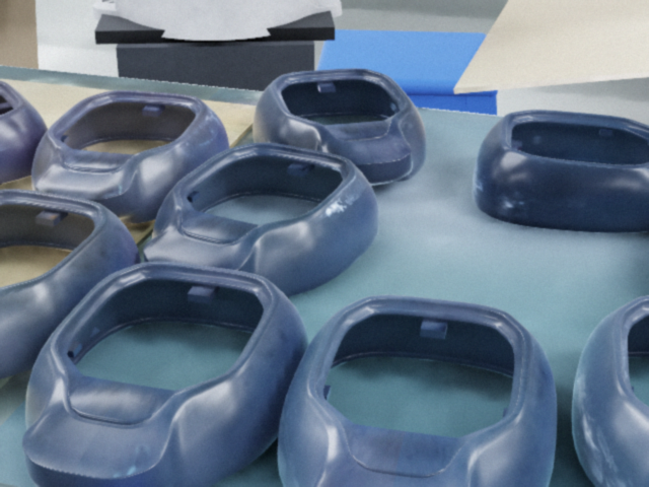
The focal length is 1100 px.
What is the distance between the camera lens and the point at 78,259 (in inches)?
16.37

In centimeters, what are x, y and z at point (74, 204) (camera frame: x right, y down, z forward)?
(-10.4, -1.6, 45.7)

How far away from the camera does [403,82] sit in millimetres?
1646

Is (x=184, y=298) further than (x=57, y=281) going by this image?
Yes

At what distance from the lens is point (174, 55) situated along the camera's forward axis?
0.779 metres

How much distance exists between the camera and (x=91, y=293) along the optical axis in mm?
393

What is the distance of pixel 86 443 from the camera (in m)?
0.329

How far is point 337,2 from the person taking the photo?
0.835m

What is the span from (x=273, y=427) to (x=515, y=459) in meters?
0.083

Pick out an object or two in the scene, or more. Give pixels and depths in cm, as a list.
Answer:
- dark blue housing (599,186): 50.0 cm

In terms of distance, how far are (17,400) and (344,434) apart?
0.131 meters

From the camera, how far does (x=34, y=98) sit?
0.665 meters

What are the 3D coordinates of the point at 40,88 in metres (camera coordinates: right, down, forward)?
(-0.176, -0.096, 0.682)

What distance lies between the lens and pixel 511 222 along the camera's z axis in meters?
0.513

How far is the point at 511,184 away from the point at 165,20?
360 mm

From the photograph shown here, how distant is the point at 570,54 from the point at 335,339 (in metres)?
0.427

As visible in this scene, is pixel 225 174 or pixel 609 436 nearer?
pixel 609 436

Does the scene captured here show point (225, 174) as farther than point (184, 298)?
Yes
